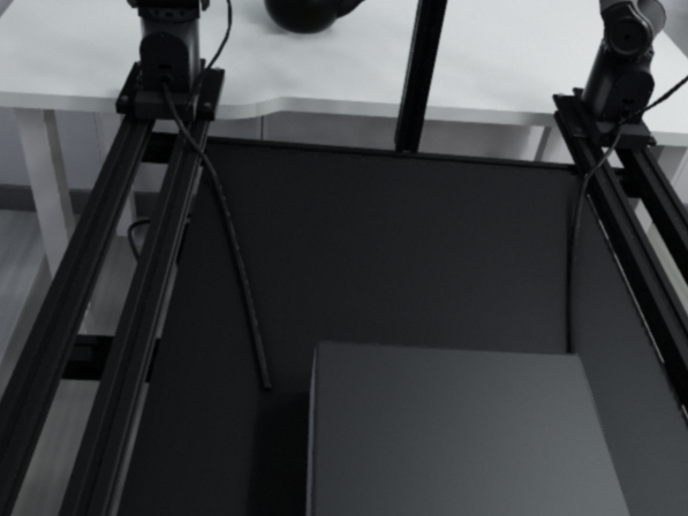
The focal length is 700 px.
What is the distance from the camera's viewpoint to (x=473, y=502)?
512 millimetres

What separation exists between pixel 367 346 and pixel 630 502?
0.255 m

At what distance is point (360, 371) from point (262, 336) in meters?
0.140

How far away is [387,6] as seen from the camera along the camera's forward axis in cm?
128.7

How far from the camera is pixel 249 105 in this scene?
39.28 inches

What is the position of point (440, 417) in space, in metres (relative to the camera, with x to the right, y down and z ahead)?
(0.077, 0.122, 0.559)

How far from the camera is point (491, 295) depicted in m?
0.756

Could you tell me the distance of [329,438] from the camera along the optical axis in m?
0.537

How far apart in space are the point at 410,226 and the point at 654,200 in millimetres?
327

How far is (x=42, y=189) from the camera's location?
117.5 cm

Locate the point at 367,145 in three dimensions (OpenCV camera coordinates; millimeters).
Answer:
(62, -295, 1789)

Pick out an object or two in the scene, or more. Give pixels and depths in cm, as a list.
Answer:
- black teapot (318, 1): 111.5 cm
- black wire (247, 290): 71.8 cm

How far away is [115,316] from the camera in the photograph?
5.444ft

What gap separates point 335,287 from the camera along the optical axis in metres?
0.743

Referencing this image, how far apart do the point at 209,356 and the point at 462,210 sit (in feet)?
1.190
